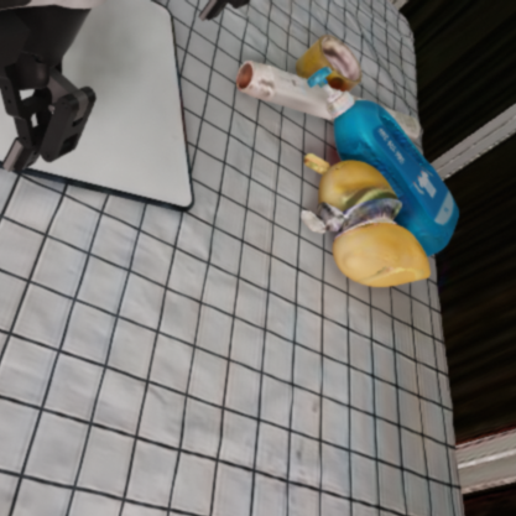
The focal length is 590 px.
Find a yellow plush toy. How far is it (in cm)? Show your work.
Pixel: (363, 235)
Edge pixels: (308, 153), (406, 281)
Span in pixels = √((406 - 308)² + (281 - 153)²) = 161 px
Physical span ≈ 19.8 cm
Depth = focal length × physical span / span in pixels = 590 × 19.8 / 161 = 72.6 cm
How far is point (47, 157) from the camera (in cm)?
41.5
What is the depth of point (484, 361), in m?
0.84
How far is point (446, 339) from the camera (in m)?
0.92
